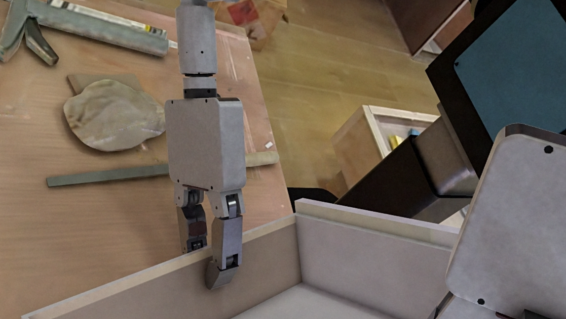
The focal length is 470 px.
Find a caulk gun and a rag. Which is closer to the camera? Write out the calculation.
Caulk gun: pixel (146, 37), depth ≈ 96.1 cm
Rag: pixel (113, 107), depth ≈ 84.5 cm
Depths: 84.5 < 96.1
Answer: rag
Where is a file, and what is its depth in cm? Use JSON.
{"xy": [67, 178], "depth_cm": 76.3}
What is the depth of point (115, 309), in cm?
63.1
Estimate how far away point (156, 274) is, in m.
0.666
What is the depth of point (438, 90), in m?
0.841
